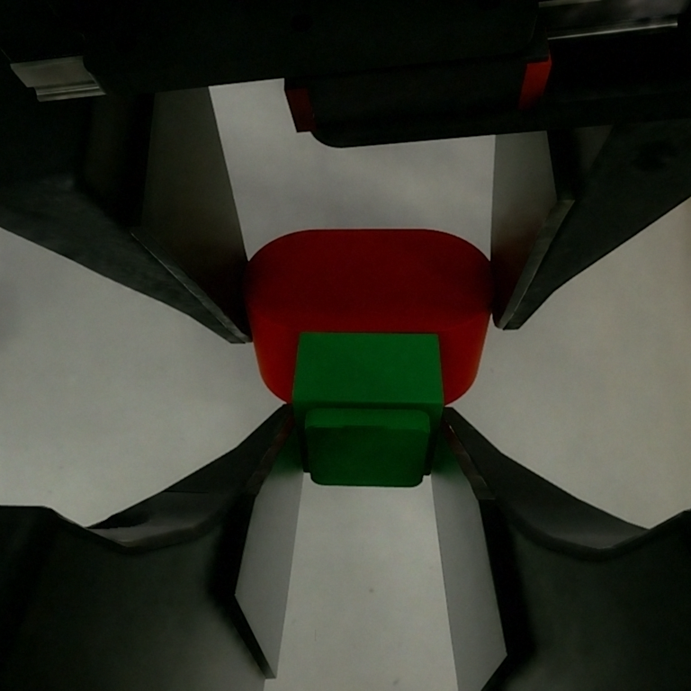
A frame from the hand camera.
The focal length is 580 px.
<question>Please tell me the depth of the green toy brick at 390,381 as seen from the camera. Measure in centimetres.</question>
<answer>12.4cm</answer>
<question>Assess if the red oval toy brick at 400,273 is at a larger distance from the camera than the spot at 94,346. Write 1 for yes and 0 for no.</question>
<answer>0</answer>
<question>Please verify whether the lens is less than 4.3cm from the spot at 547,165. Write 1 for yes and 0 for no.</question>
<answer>0</answer>
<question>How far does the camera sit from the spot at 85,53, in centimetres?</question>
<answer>6.6cm</answer>
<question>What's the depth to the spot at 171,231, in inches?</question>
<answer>4.2in</answer>
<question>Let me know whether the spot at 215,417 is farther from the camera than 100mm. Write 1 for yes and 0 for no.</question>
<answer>1</answer>
